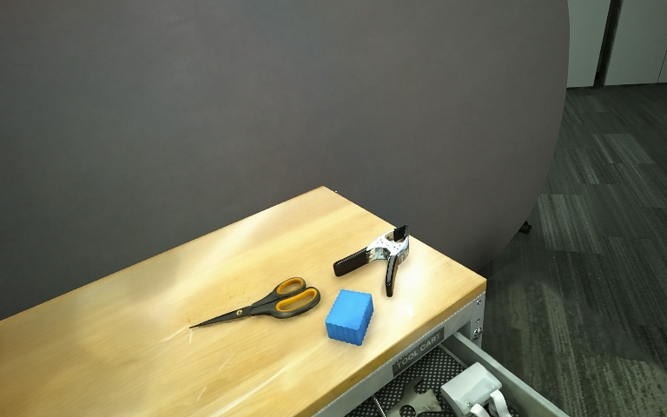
I'm curious how wide the blue block located at x=357, y=305 is. In centimeters, please.
Answer: I'd say 5.5 cm.
What's the camera's distance to the grey spanner located at x=419, y=407 in centimeters?
Answer: 47.8 cm.
